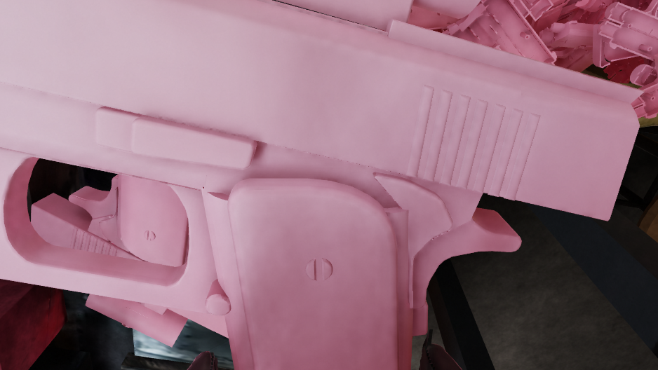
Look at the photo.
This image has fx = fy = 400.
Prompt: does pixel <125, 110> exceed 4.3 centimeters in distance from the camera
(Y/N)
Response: Y

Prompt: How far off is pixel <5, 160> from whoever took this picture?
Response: about 6.9 centimeters

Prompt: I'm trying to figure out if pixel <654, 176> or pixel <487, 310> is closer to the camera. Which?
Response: pixel <654, 176>

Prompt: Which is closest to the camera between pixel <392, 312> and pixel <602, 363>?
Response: pixel <392, 312>

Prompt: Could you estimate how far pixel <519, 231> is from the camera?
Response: about 125.0 centimeters

